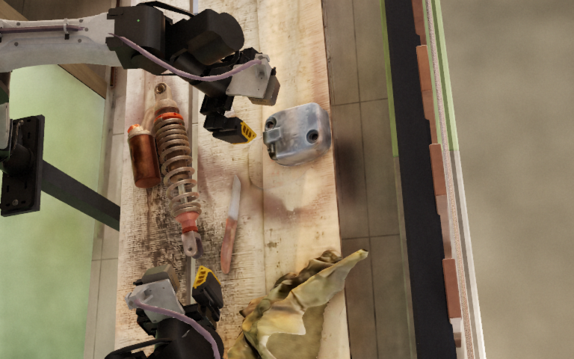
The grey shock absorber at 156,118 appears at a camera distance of 115.0 centimetres.
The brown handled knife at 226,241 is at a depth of 108.0 centimetres.
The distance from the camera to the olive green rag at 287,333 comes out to 92.7 centimetres.
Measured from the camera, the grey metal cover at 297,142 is 104.0 centimetres away.
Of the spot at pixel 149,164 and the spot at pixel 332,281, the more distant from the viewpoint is the spot at pixel 149,164.
